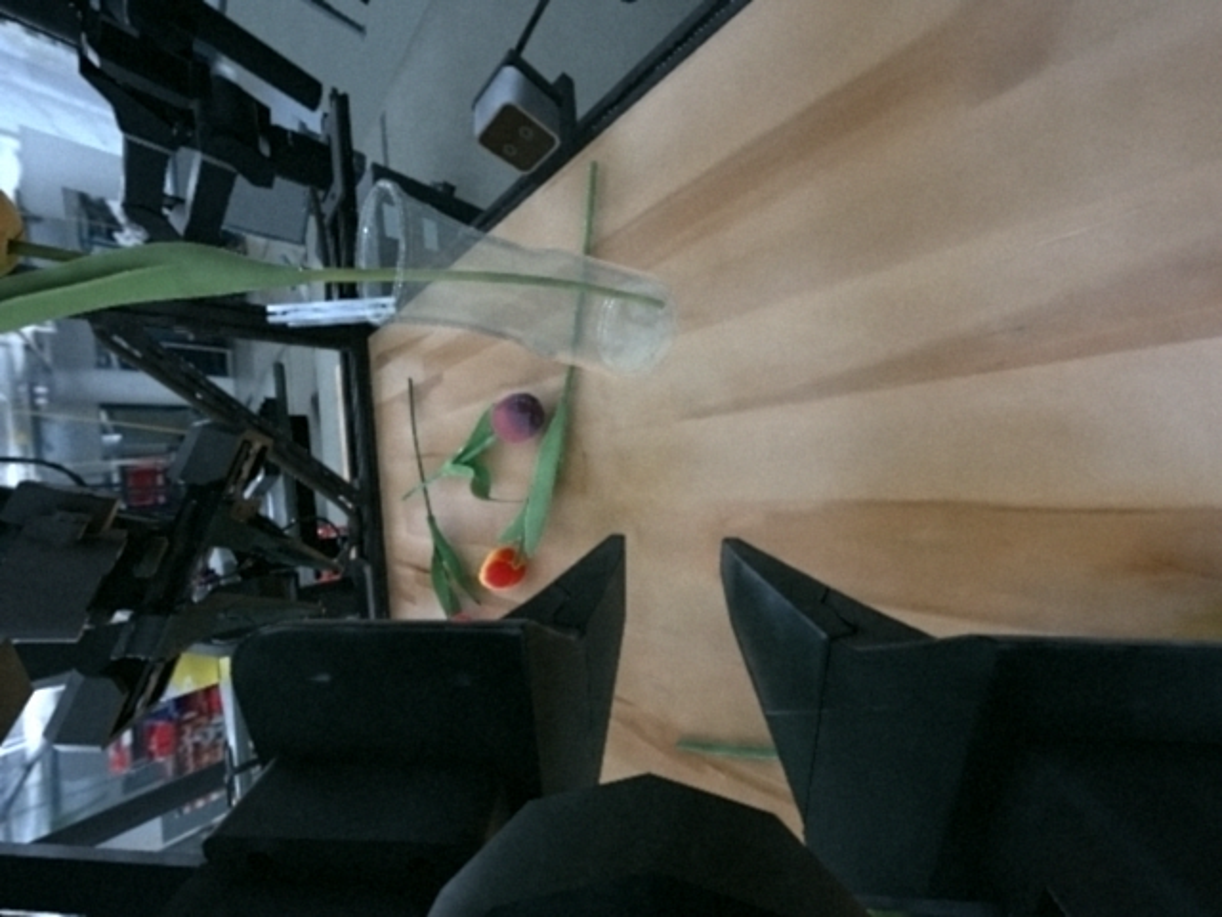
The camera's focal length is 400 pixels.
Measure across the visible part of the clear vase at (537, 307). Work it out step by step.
Real size: about 14.2 cm
Edges: (357, 243), (669, 355)
Size in pixels = sqrt((669 - 357)^2 + (355 - 243)^2) = 331 px
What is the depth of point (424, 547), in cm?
47.0
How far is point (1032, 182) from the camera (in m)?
0.128
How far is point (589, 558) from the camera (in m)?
0.088
